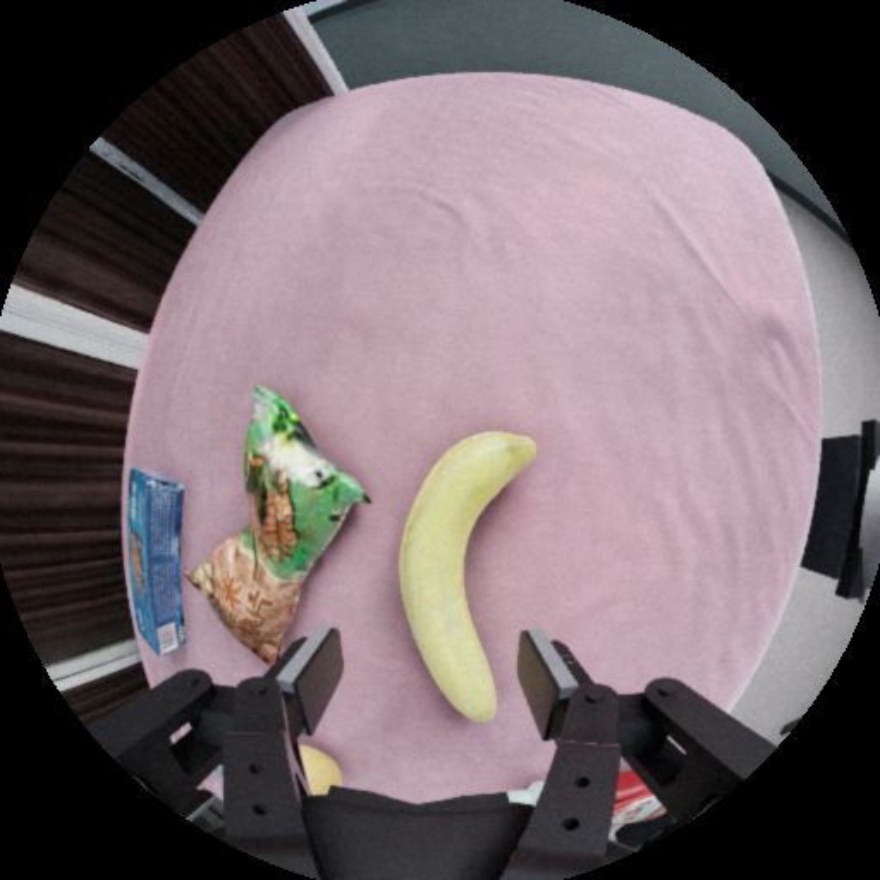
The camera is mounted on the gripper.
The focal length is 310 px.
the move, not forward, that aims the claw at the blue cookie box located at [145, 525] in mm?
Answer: Shift 263 mm left and 7 mm up.
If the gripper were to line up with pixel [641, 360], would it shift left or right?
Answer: right
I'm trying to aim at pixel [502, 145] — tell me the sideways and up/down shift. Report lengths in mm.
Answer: Needs 60 mm right and 346 mm up to point at pixel [502, 145].
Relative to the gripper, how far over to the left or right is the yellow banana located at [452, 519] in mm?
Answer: Should be 10 mm right.
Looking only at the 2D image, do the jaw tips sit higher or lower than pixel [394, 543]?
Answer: The jaw tips are lower in the 2D image.
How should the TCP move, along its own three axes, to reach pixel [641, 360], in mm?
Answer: Using the gripper's own axes, the move from the fingertips to pixel [641, 360] is 126 mm right, 130 mm up and 57 mm forward.
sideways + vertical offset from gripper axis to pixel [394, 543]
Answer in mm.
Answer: The sideways and vertical offset from the gripper's axis to pixel [394, 543] is 24 mm left and 20 mm up.
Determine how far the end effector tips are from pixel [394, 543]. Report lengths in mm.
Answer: Approximately 95 mm.
